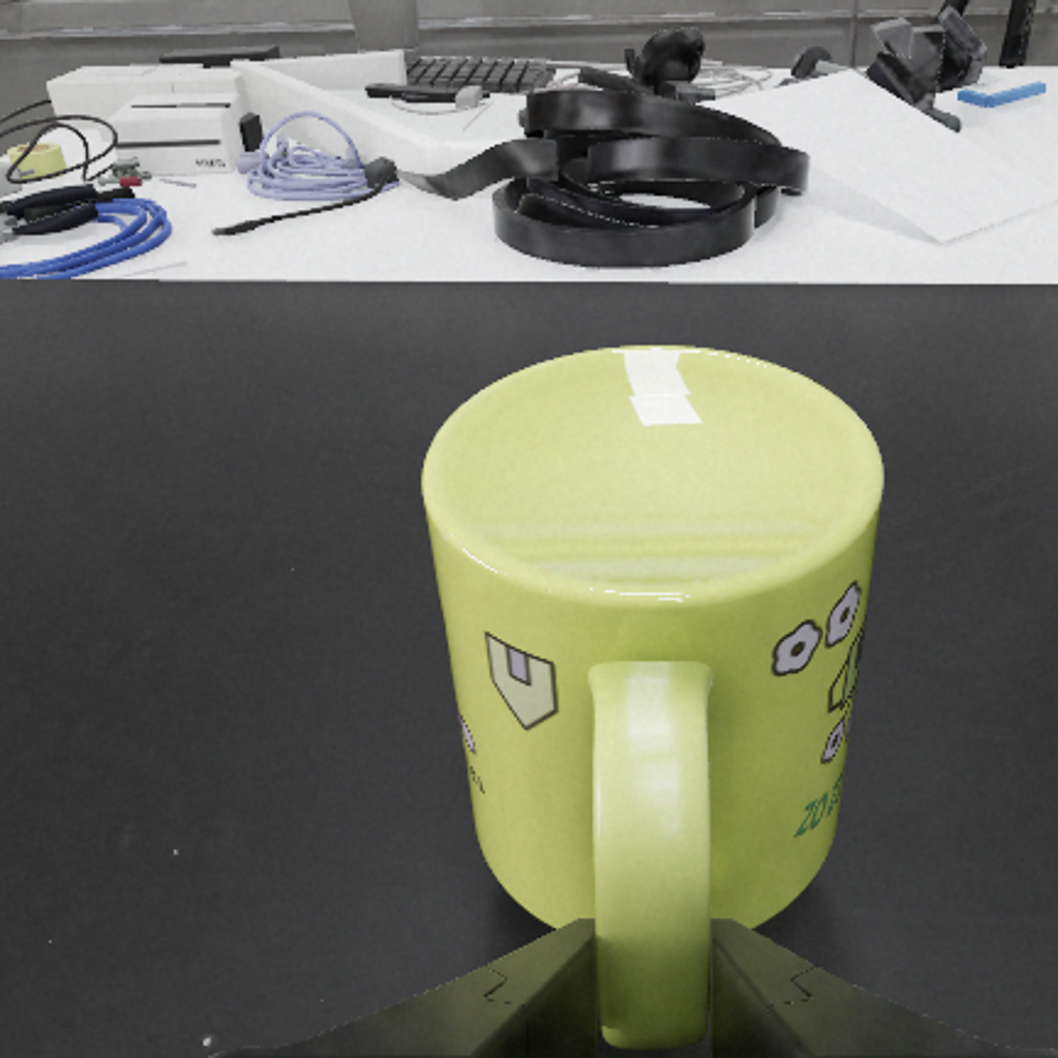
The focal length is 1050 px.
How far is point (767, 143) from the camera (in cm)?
75.2
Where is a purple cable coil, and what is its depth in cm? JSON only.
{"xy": [251, 165], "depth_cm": 93.0}
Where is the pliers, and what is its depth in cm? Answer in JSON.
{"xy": [6, 228], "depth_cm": 78.0}
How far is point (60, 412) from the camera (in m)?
0.497
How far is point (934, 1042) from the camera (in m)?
0.104
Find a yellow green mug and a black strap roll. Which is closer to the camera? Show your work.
Yellow green mug: at (701, 478), depth ≈ 18.9 cm
Black strap roll: at (581, 128), depth ≈ 75.4 cm
Depths: 18.9 < 75.4
Answer: yellow green mug
